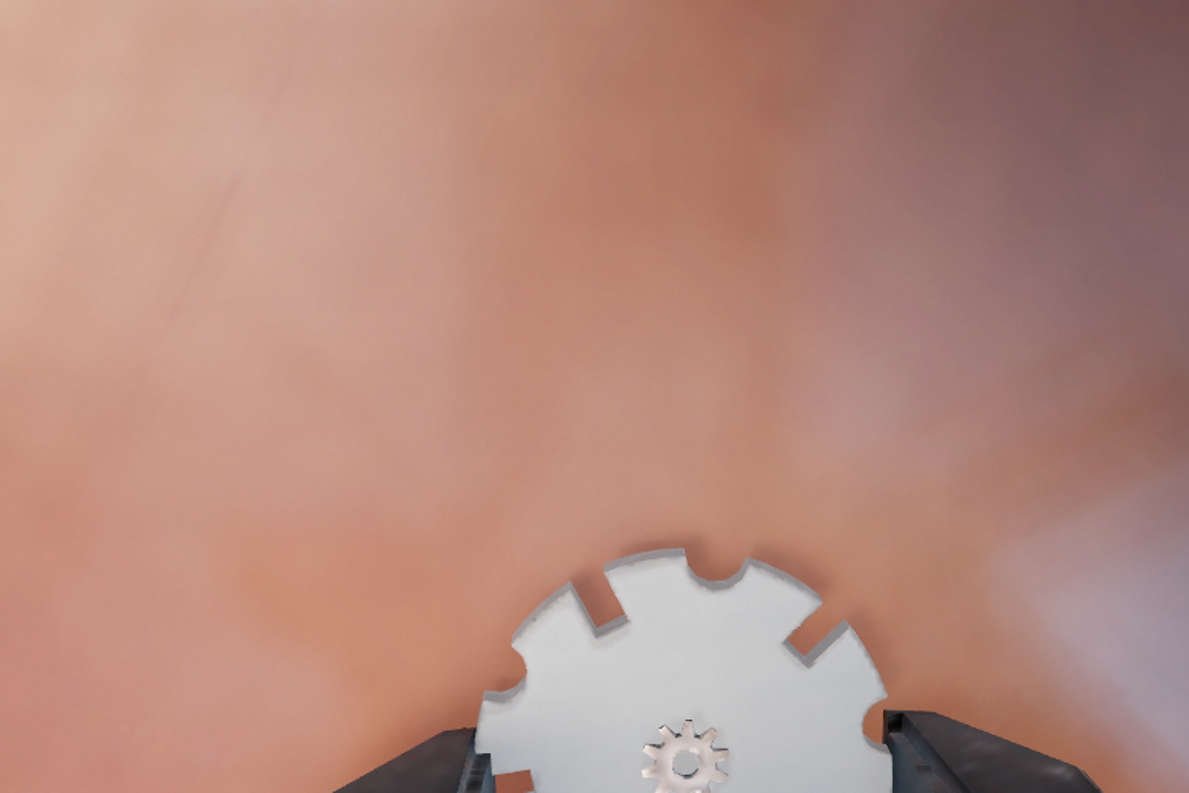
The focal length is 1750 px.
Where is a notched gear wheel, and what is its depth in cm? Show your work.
Location: (610, 741)
Endpoints: (478, 714), (866, 714)
Size in the image = 866 - 478 = 388 px
Physical size ≈ 2.6 cm
Depth = focal length * physical size / size in the image = 1750 * 2.6 / 388 = 11.7 cm
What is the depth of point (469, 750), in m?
0.115
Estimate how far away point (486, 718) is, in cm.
11.7
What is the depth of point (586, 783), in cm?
11.8
